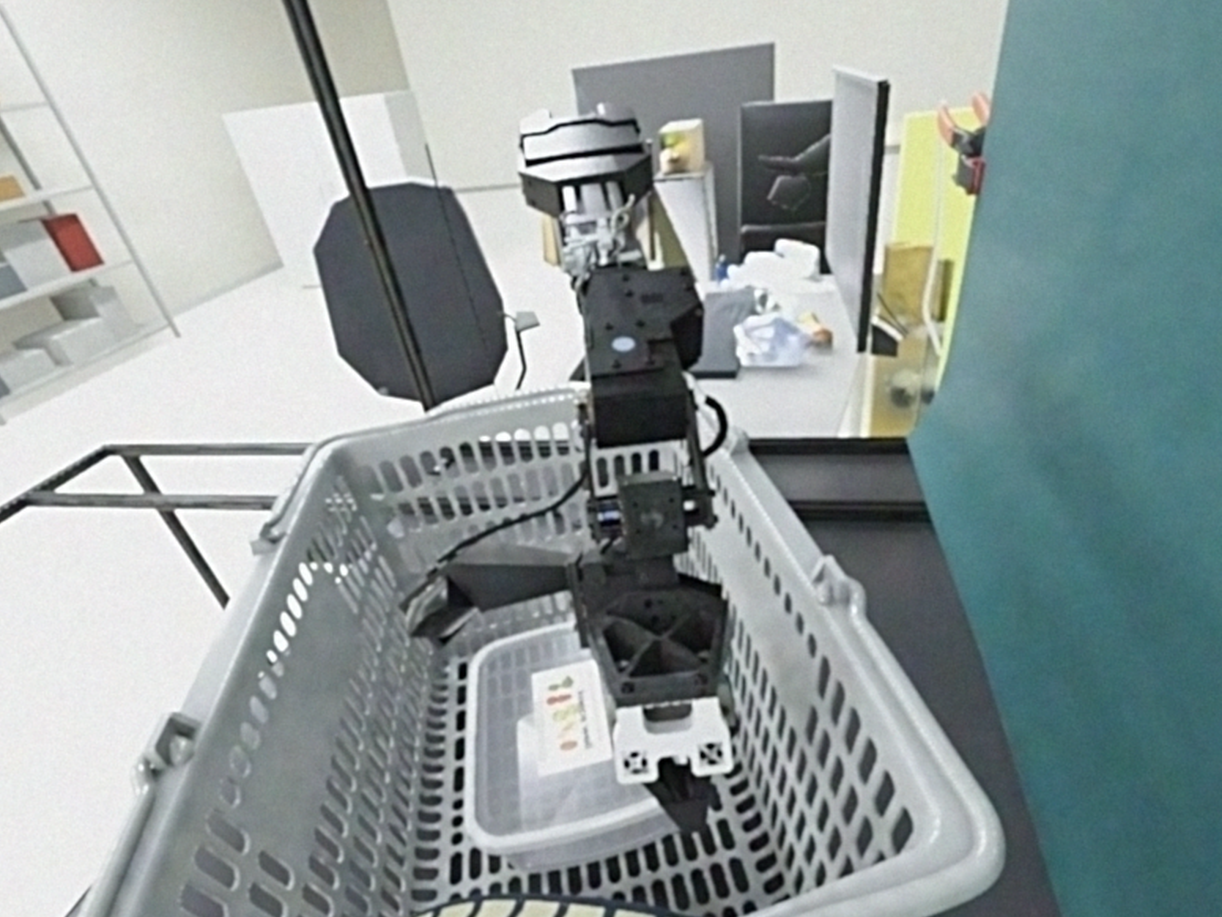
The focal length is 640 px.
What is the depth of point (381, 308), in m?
1.487
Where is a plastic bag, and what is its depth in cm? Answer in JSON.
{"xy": [756, 345], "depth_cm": 118.0}
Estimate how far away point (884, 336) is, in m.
1.264
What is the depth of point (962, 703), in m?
0.552
